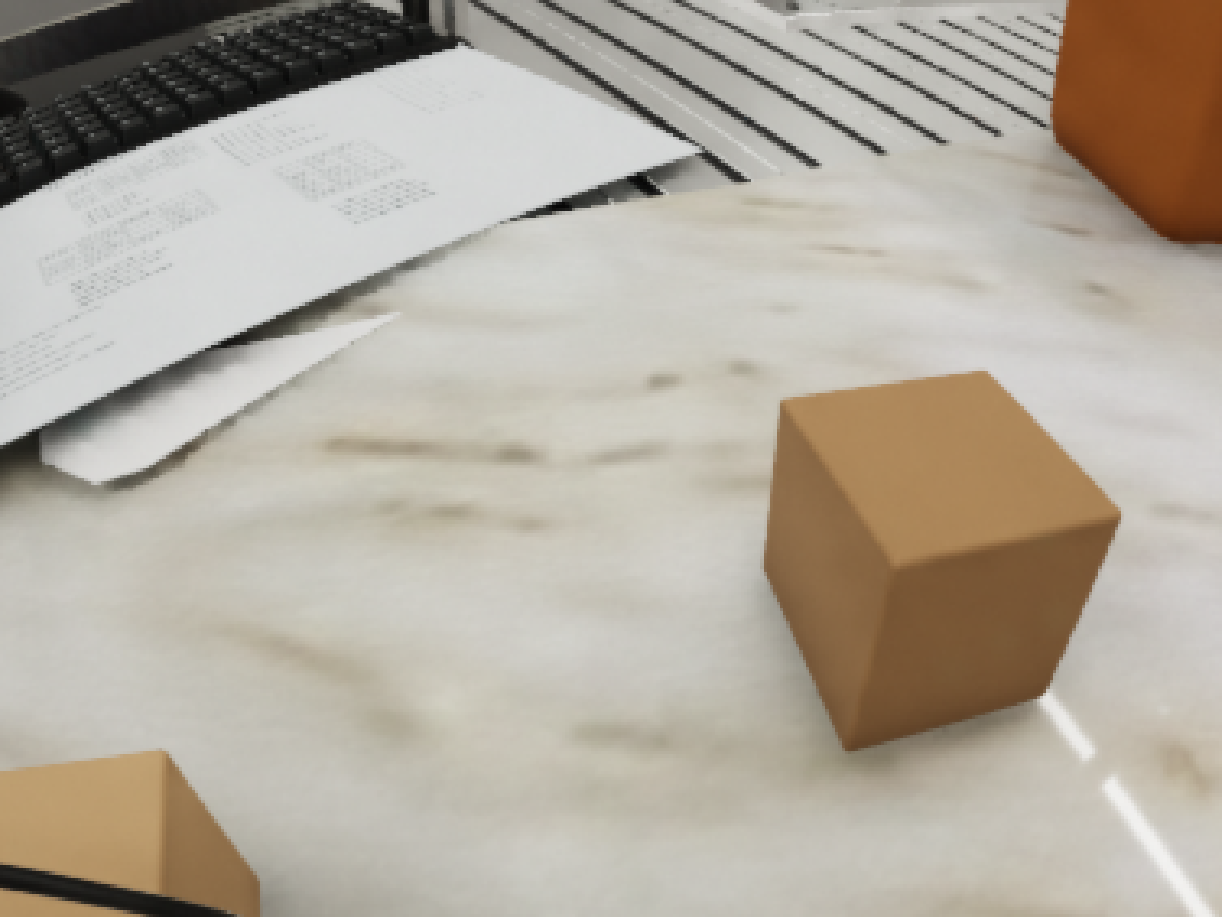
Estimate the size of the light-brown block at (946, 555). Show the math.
Real size ≈ 7.6 cm
Endpoints: (896, 380), (991, 711)
Apparent size = √((991 - 896)² + (711 - 380)²) = 344 px
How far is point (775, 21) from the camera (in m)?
0.552
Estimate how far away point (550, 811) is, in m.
0.198
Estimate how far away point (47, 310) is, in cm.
30.7
